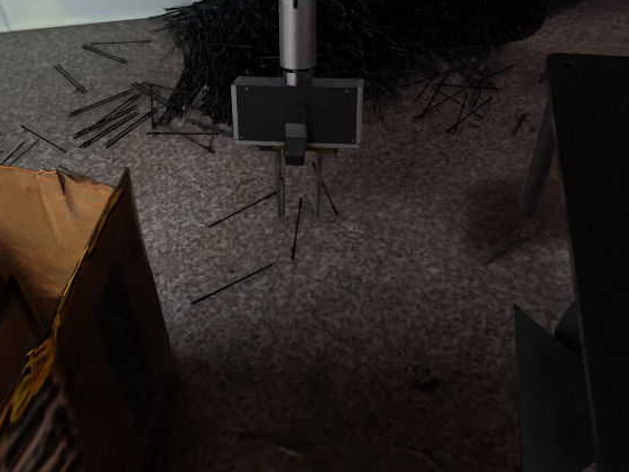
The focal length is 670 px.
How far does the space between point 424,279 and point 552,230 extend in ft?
0.647

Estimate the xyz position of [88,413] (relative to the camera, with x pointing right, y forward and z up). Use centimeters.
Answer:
(-18.2, 53.9, -14.3)

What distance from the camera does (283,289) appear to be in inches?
33.67

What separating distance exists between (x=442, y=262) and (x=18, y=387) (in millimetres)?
583

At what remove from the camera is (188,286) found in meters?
0.862

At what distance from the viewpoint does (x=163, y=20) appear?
1329 millimetres

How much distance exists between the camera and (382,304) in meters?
0.837

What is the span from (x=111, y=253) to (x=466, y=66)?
0.837 m

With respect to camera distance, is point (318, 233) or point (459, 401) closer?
point (459, 401)

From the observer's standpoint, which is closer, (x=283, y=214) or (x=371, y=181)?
(x=283, y=214)

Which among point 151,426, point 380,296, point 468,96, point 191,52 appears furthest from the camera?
point 191,52

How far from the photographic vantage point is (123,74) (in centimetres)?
120.1

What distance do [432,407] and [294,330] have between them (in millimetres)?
184

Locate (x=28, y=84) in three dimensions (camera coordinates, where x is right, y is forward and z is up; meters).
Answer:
(-0.512, 1.187, 0.271)

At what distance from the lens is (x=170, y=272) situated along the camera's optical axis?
0.878m

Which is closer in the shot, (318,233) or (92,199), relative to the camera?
(92,199)

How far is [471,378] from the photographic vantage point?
2.505ft

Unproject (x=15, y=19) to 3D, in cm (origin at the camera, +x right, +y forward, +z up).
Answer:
(-59.1, 130.7, 42.7)

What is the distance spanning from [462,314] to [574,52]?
0.637m

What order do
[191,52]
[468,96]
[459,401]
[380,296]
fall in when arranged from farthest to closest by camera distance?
1. [191,52]
2. [468,96]
3. [380,296]
4. [459,401]

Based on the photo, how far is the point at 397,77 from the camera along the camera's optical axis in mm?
1163

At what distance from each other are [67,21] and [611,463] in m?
1.286

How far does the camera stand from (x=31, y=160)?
3.416ft
